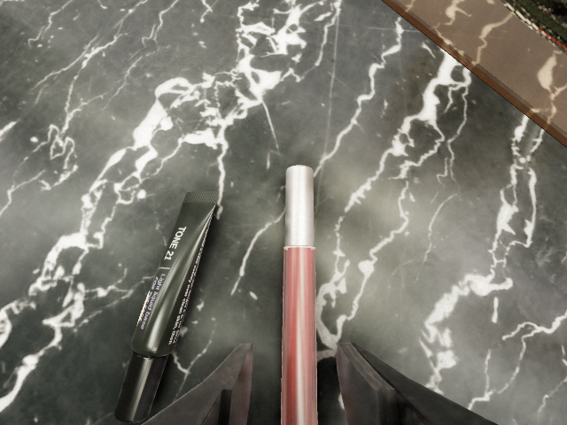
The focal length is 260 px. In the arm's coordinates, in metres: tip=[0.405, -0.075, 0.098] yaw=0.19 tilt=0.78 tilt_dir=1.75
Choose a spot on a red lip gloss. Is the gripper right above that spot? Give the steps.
Red lip gloss: at (301, 268)
Where the gripper would land: (301, 332)
Offset right in the picture ≈ 0.001 m
Offset up in the picture ≈ 0.026 m
Picture right, in the arm's axes = (cos(yaw), sin(yaw)) = (cos(0.19), sin(0.19)) = (0.982, 0.189)
Picture up, in the arm's axes = (-sin(yaw), cos(yaw)) = (-0.189, 0.982)
Move = offset right · picture right + offset up · picture up = 0.001 · (0.982, 0.189) + 0.026 · (-0.189, 0.982) = (-0.004, 0.026) m
Target = tip + move = (0.405, -0.075) + (-0.004, 0.026) = (0.401, -0.049) m
Length of the move = √((-0.004)² + 0.026²) = 0.026 m
Lined up (within 0.02 m)? 0.026 ≥ 0.02, so no
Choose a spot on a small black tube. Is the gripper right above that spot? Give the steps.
Small black tube: at (178, 281)
Where the gripper would land: (301, 332)
Offset right in the picture ≈ -0.052 m
Offset up in the picture ≈ 0.021 m
Picture right, in the arm's axes = (cos(yaw), sin(yaw)) = (cos(0.19), sin(0.19)) = (0.982, 0.189)
Picture up, in the arm's axes = (-sin(yaw), cos(yaw)) = (-0.189, 0.982)
Move = offset right · picture right + offset up · picture up = -0.052 · (0.982, 0.189) + 0.021 · (-0.189, 0.982) = (-0.055, 0.011) m
Target = tip + move = (0.405, -0.075) + (-0.055, 0.011) = (0.350, -0.064) m
Length of the move = √((-0.055)² + 0.011²) = 0.056 m
Lined up (within 0.02 m)? 0.056 ≥ 0.02, so no
